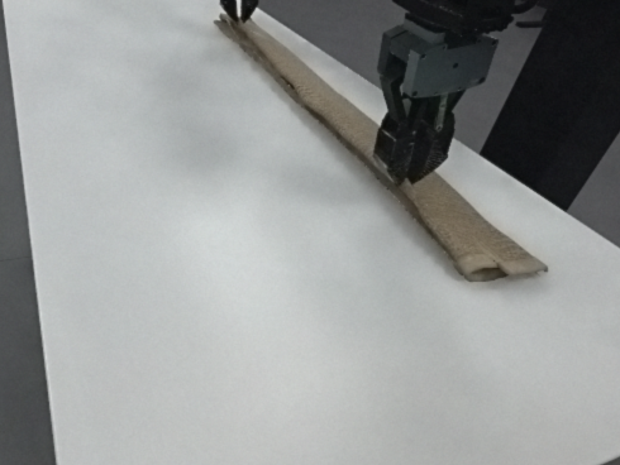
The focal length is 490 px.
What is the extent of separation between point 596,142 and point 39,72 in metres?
1.114

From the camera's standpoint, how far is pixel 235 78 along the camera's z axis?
79.5 cm

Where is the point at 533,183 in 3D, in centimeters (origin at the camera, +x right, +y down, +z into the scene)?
(44.5, -11.8, 118.6)

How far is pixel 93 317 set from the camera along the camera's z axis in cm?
37.1

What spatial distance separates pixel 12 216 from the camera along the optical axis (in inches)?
57.96

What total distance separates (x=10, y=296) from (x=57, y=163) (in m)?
0.970

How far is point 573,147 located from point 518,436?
896 mm

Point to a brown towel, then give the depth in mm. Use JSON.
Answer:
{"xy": [471, 247], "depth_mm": 538}

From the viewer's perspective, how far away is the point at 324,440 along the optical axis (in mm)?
359

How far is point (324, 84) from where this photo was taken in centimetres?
81.2

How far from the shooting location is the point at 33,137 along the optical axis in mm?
533

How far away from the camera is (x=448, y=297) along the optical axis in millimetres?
503

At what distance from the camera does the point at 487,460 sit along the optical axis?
0.387m

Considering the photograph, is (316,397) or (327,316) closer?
(316,397)

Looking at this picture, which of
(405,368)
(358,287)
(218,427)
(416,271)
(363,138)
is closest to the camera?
(218,427)

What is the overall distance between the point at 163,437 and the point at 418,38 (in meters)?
0.379

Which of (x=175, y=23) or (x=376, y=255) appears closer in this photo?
(x=376, y=255)

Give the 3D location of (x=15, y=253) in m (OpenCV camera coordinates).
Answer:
(-0.916, 0.070, 1.366)
